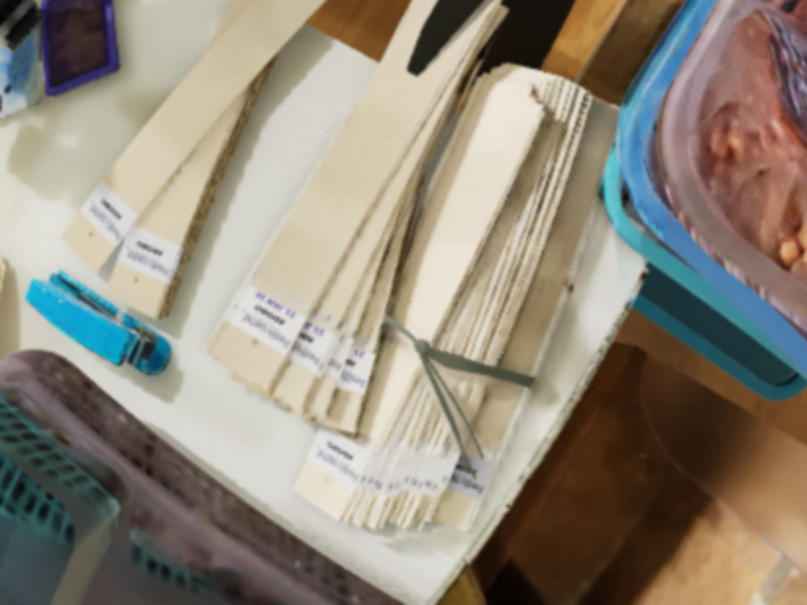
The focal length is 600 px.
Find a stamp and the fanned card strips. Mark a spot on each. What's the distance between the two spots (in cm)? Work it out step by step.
Stamp: pixel (14, 18), depth ≈ 38.6 cm
Fanned card strips: pixel (313, 222), depth ≈ 40.9 cm
Difference across the image ≈ 29.0 cm
Depth difference = 40.9 - 38.6 = 2.3 cm
Distance = sqrt(difference across the image^2 + depth difference^2) = sqrt(29.0^2 + 2.3^2) = 29.1 cm
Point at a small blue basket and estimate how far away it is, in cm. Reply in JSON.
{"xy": [6, 568], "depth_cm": 33.8}
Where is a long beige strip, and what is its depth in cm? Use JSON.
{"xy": [195, 118], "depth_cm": 42.7}
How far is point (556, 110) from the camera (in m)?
0.426
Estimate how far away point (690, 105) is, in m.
0.236
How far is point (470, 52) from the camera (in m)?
0.431
